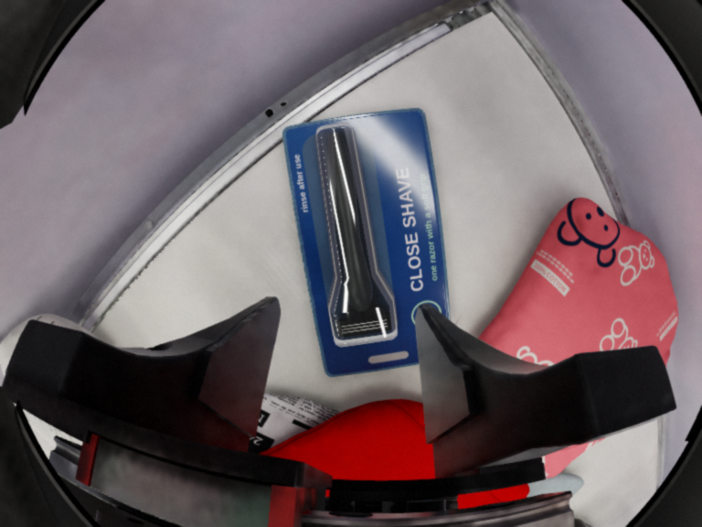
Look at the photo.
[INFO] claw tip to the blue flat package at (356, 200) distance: 81 millimetres
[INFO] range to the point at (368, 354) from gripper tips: 116 millimetres
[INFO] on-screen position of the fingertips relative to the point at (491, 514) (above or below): above
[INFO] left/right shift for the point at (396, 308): right: 34 millimetres
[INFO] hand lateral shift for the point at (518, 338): right: 123 millimetres
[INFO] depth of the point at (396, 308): 238 millimetres
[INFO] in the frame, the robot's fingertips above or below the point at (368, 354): above
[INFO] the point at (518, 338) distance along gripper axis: 15 millimetres
